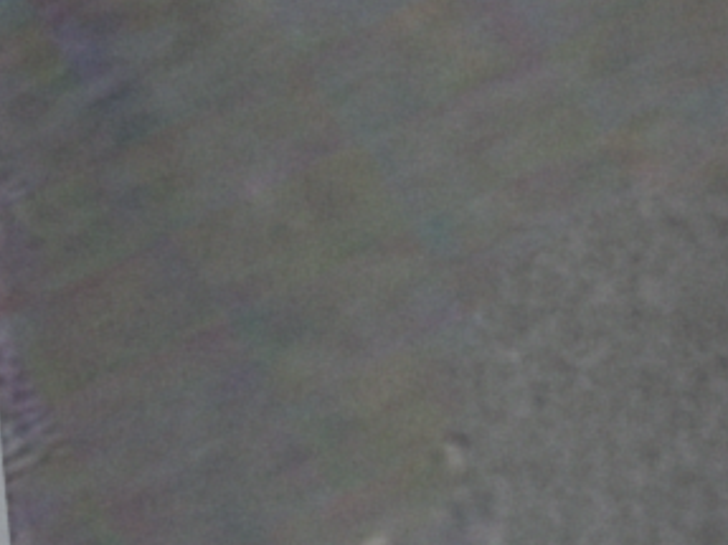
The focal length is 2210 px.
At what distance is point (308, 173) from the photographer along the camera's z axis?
29.69 inches

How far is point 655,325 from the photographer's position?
0.66 metres

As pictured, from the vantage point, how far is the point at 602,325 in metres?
0.67

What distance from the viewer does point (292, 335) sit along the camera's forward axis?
76.7 centimetres

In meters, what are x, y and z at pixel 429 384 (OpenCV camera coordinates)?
(0.022, 0.036, 0.724)

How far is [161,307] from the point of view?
2.667 feet

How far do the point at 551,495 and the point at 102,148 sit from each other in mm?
236

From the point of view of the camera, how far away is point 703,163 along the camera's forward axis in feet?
2.10

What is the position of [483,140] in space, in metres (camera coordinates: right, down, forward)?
(0.038, -0.042, 0.698)

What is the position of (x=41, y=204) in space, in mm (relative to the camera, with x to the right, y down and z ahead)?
(-121, -26, 855)

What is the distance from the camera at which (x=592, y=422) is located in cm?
67.8

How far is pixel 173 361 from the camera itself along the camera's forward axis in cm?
81.1

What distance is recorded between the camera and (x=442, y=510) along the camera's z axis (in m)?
0.72
